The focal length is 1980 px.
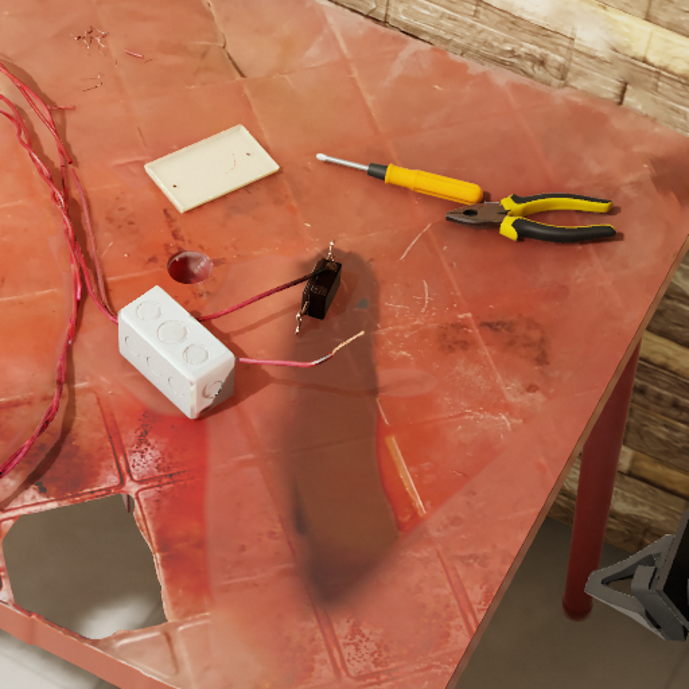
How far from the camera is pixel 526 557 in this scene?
8.437 ft

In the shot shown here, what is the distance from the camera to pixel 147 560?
253.1 centimetres

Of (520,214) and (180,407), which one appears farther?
(520,214)

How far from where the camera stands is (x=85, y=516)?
8.426ft

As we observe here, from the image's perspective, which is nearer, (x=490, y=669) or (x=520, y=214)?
(x=520, y=214)

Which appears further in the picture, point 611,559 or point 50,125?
point 611,559

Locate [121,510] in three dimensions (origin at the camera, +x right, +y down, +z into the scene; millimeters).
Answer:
(-290, 216, 2577)

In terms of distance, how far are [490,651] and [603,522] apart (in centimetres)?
24.6

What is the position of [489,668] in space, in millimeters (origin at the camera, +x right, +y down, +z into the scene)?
(180, 403, 2463)

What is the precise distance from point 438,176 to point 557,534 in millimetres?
800

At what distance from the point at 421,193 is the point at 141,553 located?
2.617ft

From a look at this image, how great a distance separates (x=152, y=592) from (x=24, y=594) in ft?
0.52

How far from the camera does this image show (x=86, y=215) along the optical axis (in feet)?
6.22

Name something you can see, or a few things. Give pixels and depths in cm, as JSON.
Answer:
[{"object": "red twisted wire", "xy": [51, 123], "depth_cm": 195.2}, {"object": "screwdriver", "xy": [460, 191], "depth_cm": 193.1}, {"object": "cream cover plate", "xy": [189, 171], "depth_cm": 194.4}, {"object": "white junction box", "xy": [176, 374], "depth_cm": 172.3}]

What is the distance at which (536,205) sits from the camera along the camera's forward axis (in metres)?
1.93

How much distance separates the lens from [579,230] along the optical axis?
1.91m

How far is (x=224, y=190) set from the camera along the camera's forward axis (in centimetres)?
193.1

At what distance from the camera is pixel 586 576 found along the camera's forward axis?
2438 mm
